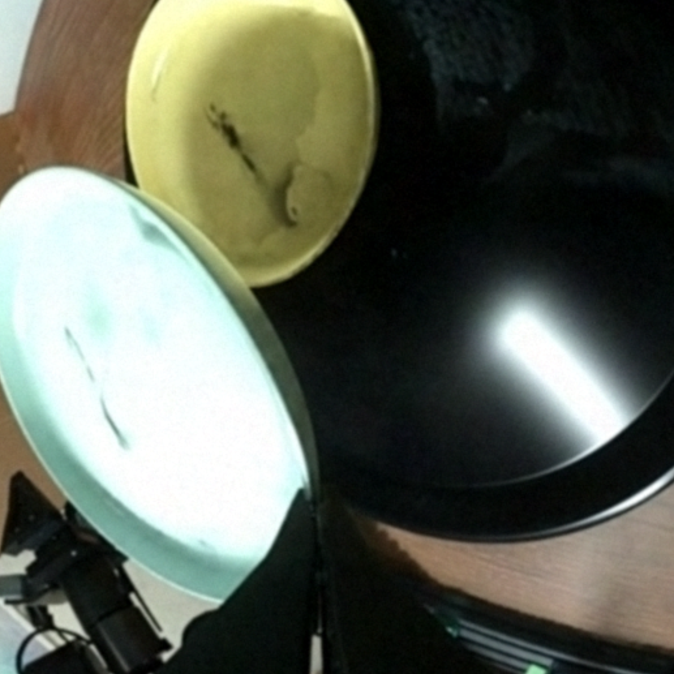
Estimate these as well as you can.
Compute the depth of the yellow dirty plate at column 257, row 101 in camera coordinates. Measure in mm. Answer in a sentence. I'd estimate 165 millimeters.
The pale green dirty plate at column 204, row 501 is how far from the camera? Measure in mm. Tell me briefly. Approximately 133 millimeters.
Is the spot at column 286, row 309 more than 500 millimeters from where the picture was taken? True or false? false
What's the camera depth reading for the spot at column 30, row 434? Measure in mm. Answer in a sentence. The spot at column 30, row 434 sits about 157 millimeters away.
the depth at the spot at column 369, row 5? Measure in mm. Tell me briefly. Roughly 116 millimeters from the viewpoint.
